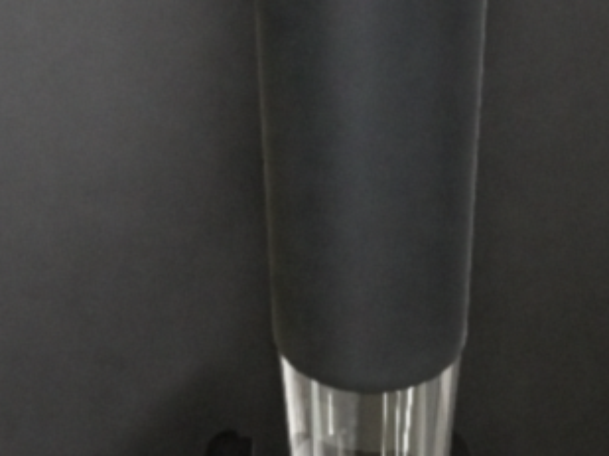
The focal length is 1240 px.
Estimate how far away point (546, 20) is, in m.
0.085
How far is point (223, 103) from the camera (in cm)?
8.7
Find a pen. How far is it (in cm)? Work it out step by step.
Position in the image: (369, 26)
Endpoints: (258, 75), (480, 75)
Size in pixels = 480 - 258 = 222 px
True size ≈ 1.0 cm
Depth = focal length · true size / size in pixels = 1240 · 1.0 / 222 = 5.6 cm
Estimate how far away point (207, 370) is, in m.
0.099
